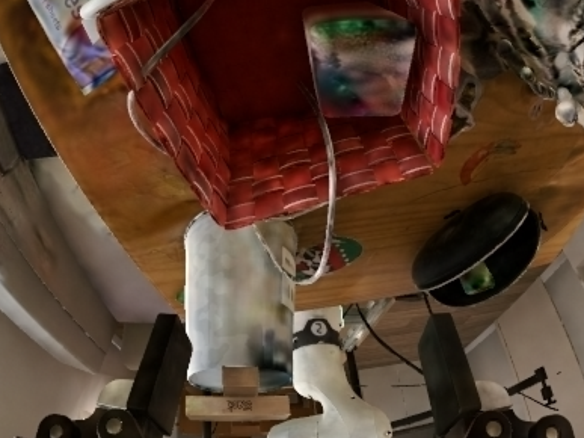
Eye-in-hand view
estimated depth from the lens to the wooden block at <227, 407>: 20 cm
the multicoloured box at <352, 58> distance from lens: 14 cm
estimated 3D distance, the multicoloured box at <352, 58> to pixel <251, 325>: 18 cm
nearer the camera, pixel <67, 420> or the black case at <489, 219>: pixel <67, 420>
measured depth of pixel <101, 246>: 116 cm
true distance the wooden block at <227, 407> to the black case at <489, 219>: 28 cm
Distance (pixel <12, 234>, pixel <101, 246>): 40 cm
